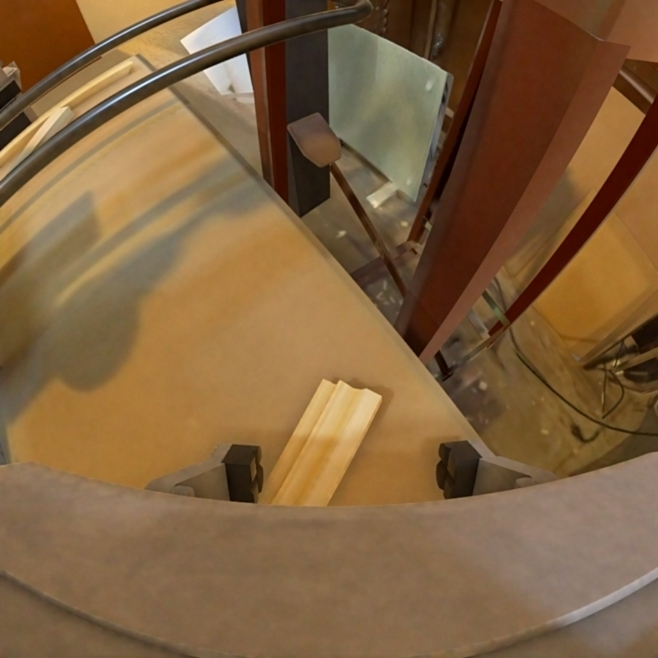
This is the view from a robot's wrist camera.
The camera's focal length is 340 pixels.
- please estimate depth for the point at [474, 605]
[cm]
- 3.4cm
- Which one's further back, the pale wood molding at [316, 481] or the dark cable at [607, 425]?
- the dark cable
- Answer this for the image: the point at [15, 130] closer to the camera than the point at [340, 112]? (Y/N)
- Y
- I need to know: is the point at [396, 507] over 10cm from the camera? (Y/N)
- N
- I want to know how far the point at [437, 196] is from the camera. [cm]
- 74.9cm
